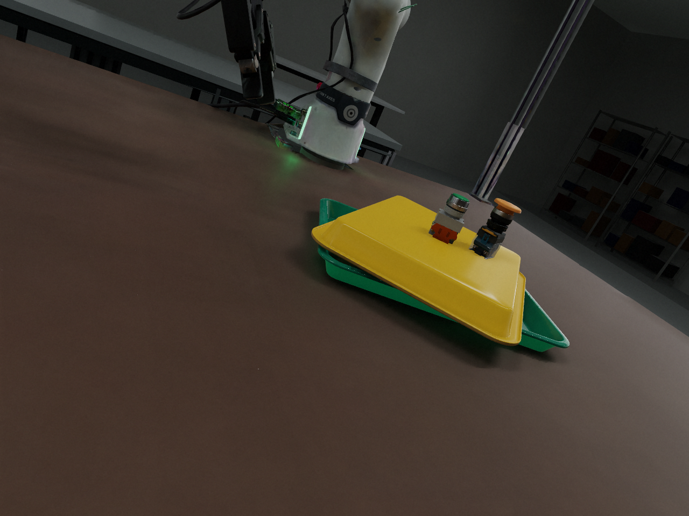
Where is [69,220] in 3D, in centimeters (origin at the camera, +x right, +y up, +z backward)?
(-25.3, 3.4, -45.1)

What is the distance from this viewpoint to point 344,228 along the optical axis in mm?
559

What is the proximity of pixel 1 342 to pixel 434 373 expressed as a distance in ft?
1.12

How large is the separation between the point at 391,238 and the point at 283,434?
305mm

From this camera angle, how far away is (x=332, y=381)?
39.0 centimetres

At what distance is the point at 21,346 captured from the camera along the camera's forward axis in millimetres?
297

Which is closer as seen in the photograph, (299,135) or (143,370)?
(143,370)

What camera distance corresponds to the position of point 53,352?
0.30 m

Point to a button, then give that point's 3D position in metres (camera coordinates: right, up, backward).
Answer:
[496, 226], at (0.203, 0.042, -0.656)

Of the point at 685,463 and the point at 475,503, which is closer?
the point at 475,503

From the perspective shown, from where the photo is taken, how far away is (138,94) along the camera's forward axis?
1.00 m

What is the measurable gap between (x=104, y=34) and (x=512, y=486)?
68.62 inches

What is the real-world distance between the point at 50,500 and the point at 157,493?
0.05 meters

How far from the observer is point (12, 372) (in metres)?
0.28

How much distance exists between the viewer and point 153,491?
0.25m

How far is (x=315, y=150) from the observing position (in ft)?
3.54

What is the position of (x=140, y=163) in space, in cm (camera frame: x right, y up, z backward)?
(-27.3, 12.7, -65.6)

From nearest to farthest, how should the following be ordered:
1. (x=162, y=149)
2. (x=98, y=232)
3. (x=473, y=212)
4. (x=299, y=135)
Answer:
1. (x=98, y=232)
2. (x=162, y=149)
3. (x=299, y=135)
4. (x=473, y=212)

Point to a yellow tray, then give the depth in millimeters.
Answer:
(482,285), 554 millimeters
